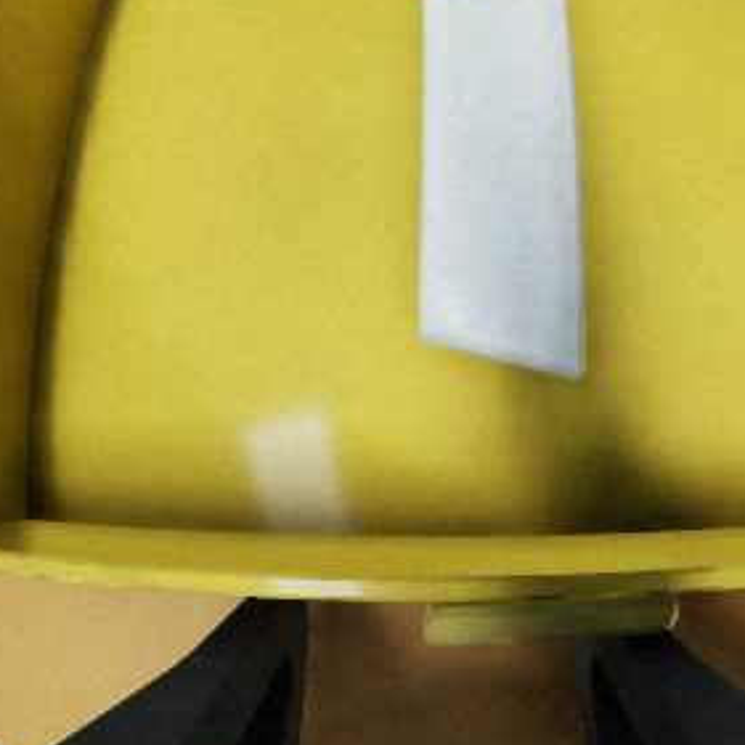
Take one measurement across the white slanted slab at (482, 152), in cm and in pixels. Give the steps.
Real span ≈ 2.9 cm
Opposite edges: (421, 152), (579, 152)
Span in pixels = 579 - 421 = 158 px
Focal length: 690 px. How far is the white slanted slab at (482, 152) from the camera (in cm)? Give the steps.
Distance from the camera = focal length · real span / span in pixels = 690 · 2.9 / 158 = 12.7 cm
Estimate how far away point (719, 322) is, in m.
0.12
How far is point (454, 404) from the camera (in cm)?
12.2
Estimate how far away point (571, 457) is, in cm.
12.1
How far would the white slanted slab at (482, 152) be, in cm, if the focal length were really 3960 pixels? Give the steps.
Distance from the camera = focal length · real span / span in pixels = 3960 · 2.9 / 158 = 72.7 cm
